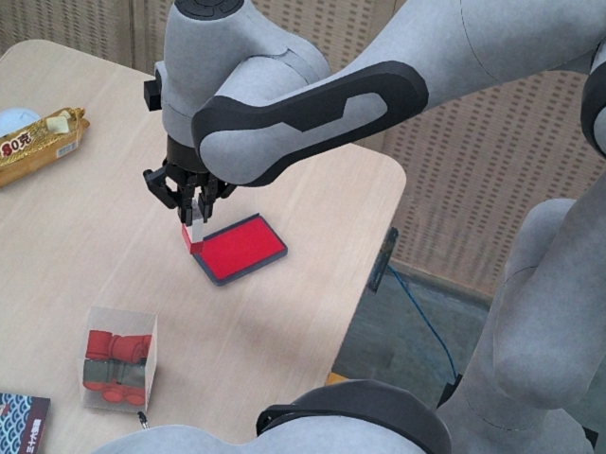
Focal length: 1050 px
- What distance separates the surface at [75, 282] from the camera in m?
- The camera is 1.47 m from the surface at [75, 282].
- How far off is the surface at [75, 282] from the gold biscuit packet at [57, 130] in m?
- Close to 0.25 m.
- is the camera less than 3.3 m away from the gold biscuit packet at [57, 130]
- yes
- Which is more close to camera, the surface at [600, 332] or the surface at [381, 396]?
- The closer one is the surface at [381, 396].
